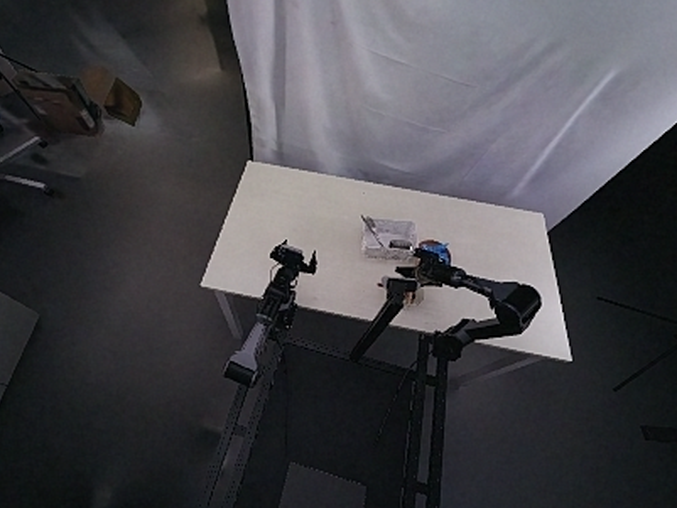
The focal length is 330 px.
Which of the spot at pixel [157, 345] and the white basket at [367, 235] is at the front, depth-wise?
white basket at [367, 235]
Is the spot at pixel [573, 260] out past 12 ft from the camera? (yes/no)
No.
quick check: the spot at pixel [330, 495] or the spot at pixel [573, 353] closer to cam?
spot at pixel [330, 495]
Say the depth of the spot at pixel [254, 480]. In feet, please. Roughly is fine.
3
